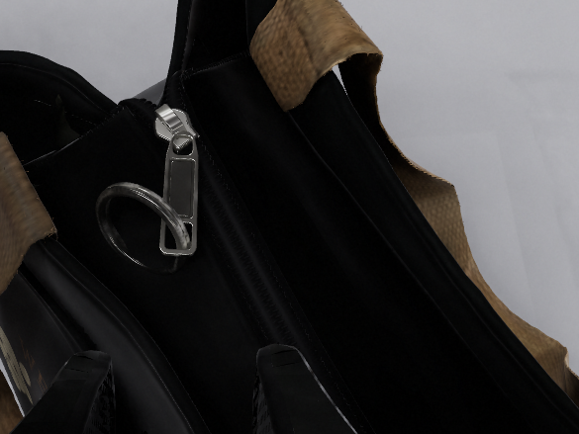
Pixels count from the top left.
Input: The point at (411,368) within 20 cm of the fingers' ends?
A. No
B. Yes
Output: B
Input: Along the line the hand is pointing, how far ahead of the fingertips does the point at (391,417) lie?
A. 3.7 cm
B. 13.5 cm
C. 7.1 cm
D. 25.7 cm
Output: A
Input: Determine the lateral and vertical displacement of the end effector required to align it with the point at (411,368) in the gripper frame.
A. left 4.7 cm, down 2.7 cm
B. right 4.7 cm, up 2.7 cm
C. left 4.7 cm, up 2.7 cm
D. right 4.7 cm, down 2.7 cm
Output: D
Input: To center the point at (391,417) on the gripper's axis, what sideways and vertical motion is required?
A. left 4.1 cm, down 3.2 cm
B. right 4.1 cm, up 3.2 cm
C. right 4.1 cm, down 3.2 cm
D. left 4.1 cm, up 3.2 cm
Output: C
